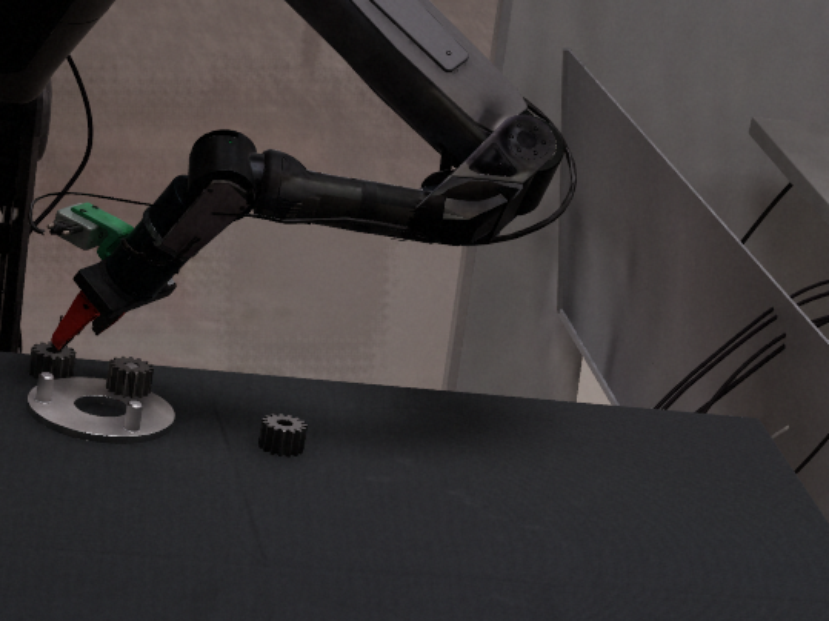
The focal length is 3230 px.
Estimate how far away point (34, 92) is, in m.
3.249
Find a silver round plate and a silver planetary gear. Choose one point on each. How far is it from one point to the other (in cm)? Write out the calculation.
Silver round plate: at (48, 392), depth ≈ 297.4 cm
Silver planetary gear: at (117, 369), depth ≈ 301.9 cm
Gap across the image ≈ 6.4 cm
Depth gap = 301.9 - 297.4 = 4.5 cm
Distance = sqrt(gap across the image^2 + depth gap^2) = sqrt(6.4^2 + 4.5^2) = 7.8 cm
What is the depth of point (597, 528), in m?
2.924
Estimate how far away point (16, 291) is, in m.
3.376
